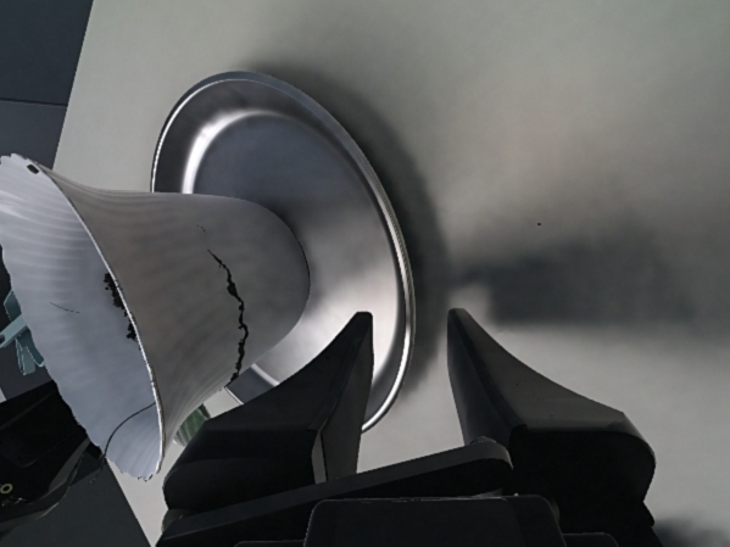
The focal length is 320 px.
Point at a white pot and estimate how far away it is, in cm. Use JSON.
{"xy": [182, 335], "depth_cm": 10.4}
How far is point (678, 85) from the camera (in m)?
0.09
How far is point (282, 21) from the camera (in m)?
0.14
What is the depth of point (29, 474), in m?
0.15
